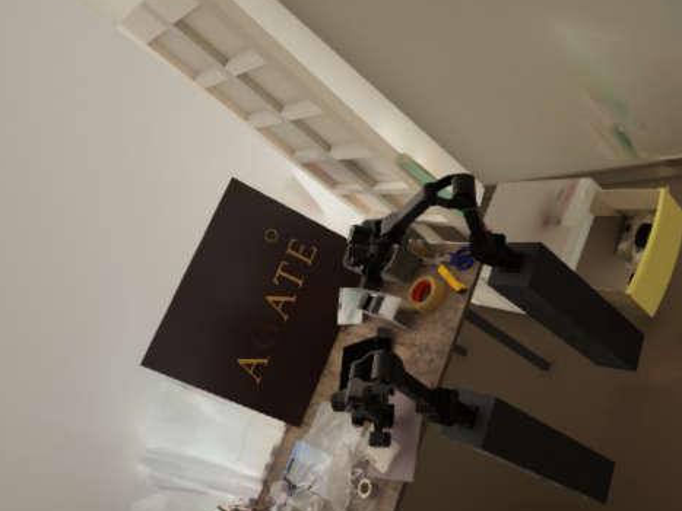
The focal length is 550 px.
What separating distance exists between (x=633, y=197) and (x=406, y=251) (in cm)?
83.5

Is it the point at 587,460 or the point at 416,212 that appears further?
the point at 587,460

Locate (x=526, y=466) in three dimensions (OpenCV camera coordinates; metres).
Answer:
(0.518, 0.590, 1.544)

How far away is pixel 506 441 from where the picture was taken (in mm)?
1487

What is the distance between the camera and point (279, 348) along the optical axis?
1.97m

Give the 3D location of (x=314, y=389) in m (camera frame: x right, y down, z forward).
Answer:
(-0.096, 0.487, 2.006)

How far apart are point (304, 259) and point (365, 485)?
80.7cm

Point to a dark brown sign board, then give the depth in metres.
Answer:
(246, 316), 1.930 metres

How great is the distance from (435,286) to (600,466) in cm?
80.4

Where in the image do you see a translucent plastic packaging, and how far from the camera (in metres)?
(313, 457), 1.795 metres

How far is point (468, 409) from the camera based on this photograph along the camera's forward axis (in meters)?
1.45

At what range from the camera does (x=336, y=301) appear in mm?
2065

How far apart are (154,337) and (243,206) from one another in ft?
1.77

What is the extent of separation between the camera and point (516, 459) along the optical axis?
1515 mm

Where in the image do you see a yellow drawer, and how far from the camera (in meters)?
[617, 240], 2.083 meters

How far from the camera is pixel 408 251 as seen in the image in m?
1.87

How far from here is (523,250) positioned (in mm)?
1617

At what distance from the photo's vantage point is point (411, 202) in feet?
4.74

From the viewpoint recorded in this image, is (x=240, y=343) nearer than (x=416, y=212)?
No

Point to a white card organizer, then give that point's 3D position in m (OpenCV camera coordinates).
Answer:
[403, 314], at (0.201, 0.190, 1.775)

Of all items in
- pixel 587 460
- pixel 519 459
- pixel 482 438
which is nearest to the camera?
pixel 482 438
